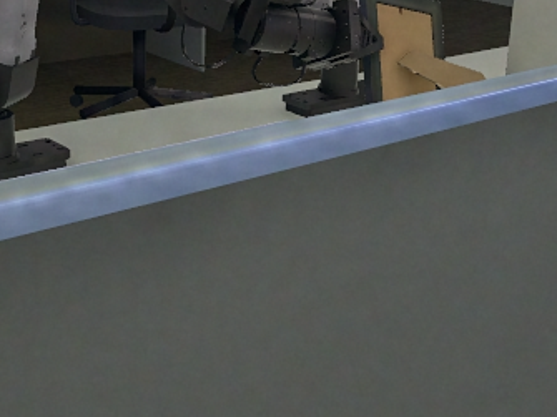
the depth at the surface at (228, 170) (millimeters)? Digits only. 543
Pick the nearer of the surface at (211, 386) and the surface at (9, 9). surface at (211, 386)
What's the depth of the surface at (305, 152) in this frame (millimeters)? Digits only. 578
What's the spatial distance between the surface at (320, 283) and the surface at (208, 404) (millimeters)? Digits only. 106
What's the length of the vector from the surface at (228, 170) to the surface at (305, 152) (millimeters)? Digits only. 58
